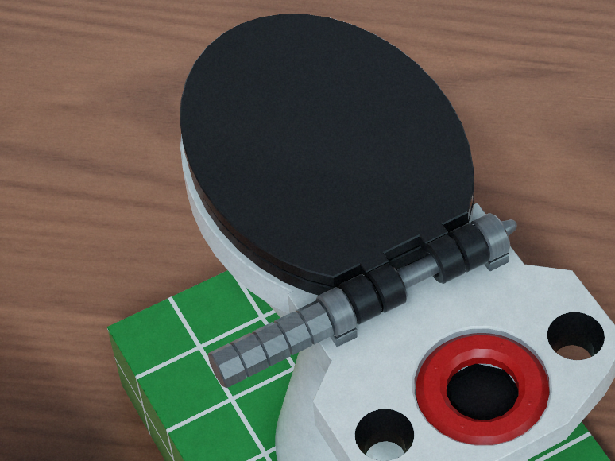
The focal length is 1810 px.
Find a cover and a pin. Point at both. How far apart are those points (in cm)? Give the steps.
Cover: at (331, 207), depth ≈ 53.7 cm
Pin: at (283, 342), depth ≈ 51.1 cm
Difference across the image ≈ 4.0 cm
Depth difference = 53.7 - 51.1 = 2.6 cm
Distance = √(difference across the image² + depth difference²) = √(4.0² + 2.6²) = 4.8 cm
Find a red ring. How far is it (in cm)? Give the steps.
Location: (442, 366)
Edges: (416, 389), (549, 389)
Size in the image = 549 - 416 = 133 px
True size ≈ 3.8 cm
Depth = focal length × true size / size in the image = 1810 × 3.8 / 133 = 51.7 cm
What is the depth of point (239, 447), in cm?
64.5
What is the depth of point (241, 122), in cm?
55.8
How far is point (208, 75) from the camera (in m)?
0.570
